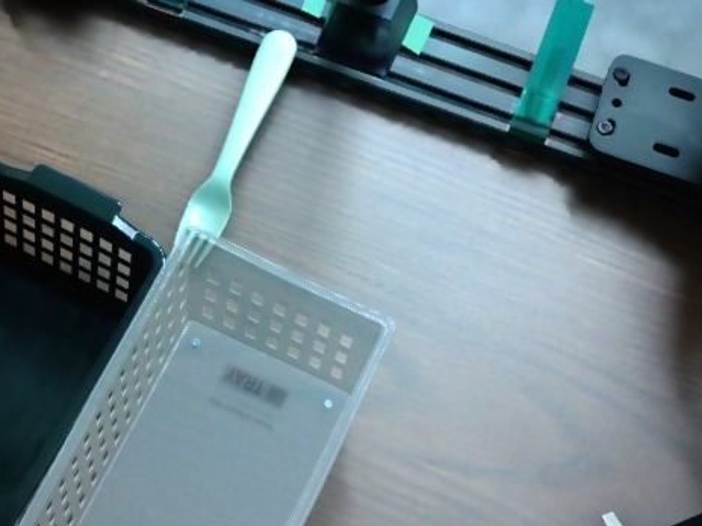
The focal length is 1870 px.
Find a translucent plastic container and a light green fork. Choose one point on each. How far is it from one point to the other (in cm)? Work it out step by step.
Translucent plastic container: pixel (239, 487), depth ≈ 103.3 cm
Light green fork: pixel (215, 216), depth ≈ 110.0 cm
Difference across the image ≈ 15.3 cm
Depth difference = 110.0 - 103.3 = 6.7 cm
Total distance = sqrt(difference across the image^2 + depth difference^2) = sqrt(15.3^2 + 6.7^2) = 16.7 cm
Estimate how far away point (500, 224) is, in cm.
111.6
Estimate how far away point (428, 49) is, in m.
1.139
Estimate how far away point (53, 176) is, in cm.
100.3
